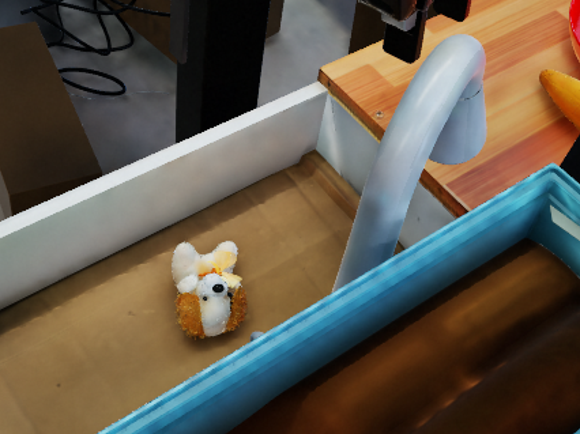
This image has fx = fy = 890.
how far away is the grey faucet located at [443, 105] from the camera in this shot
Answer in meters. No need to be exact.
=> approx. 0.34 m
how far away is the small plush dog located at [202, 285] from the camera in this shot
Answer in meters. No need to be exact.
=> approx. 0.60 m
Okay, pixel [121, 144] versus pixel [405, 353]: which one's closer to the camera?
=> pixel [405, 353]
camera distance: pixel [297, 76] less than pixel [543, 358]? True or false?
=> false
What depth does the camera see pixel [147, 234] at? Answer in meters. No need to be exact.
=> approx. 0.65 m
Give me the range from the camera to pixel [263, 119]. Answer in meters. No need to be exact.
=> approx. 0.64 m
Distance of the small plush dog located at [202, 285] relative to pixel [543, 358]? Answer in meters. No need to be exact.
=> approx. 0.30 m
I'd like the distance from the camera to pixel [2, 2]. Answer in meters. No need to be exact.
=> approx. 1.50 m
